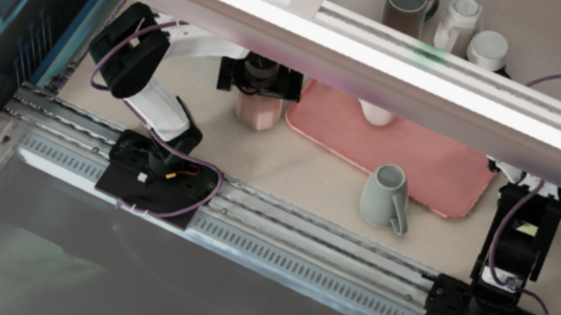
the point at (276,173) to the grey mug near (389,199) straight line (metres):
0.23
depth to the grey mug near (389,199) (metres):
2.59
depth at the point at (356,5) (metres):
2.93
